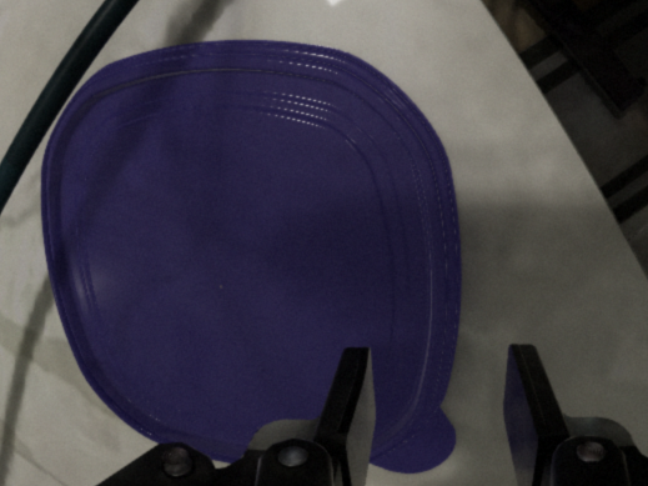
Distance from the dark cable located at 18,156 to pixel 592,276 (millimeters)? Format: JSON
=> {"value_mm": 198}
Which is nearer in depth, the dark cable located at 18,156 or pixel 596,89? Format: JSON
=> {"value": "dark cable located at 18,156"}
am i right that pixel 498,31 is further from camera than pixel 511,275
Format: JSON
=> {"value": false}
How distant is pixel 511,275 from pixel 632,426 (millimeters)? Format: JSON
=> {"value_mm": 93}
